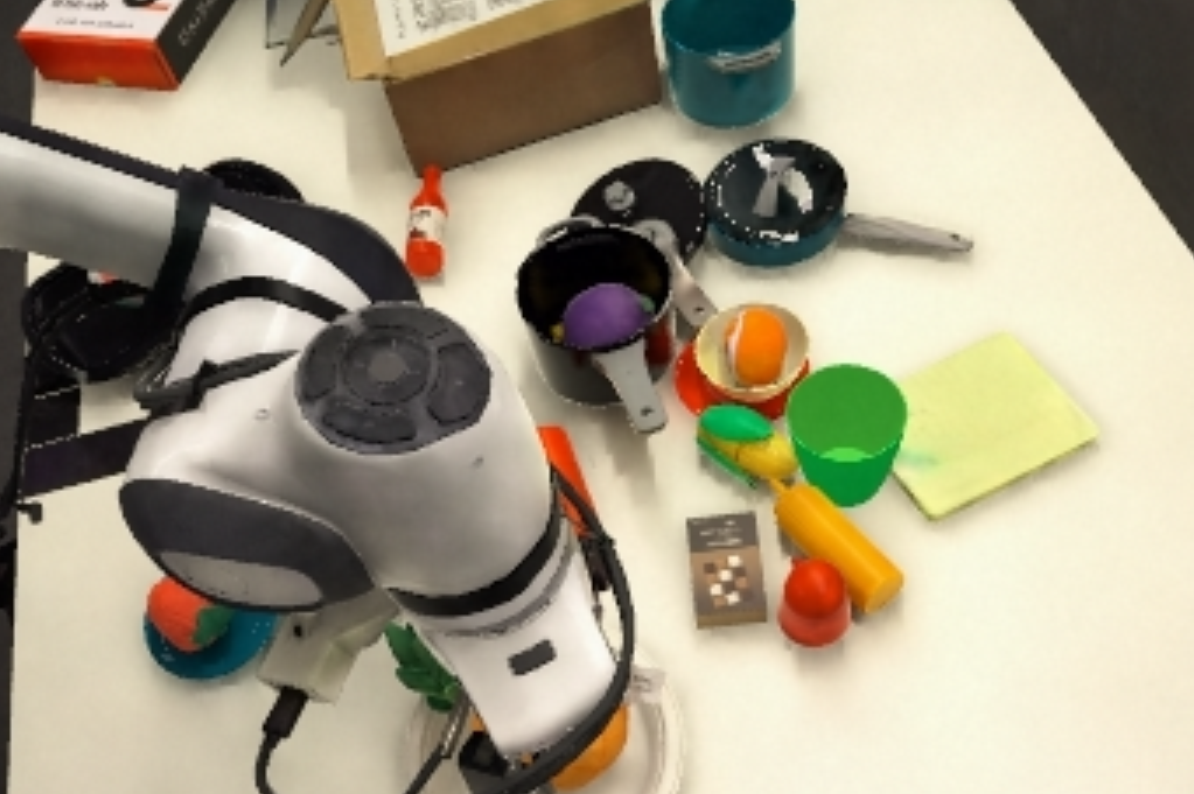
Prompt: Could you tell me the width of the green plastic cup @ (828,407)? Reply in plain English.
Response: That'd be about 7.3 cm.

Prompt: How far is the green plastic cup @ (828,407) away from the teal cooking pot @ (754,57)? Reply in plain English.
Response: Roughly 32.2 cm in a straight line.

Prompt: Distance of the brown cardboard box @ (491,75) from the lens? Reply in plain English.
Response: Maybe 106.2 cm.

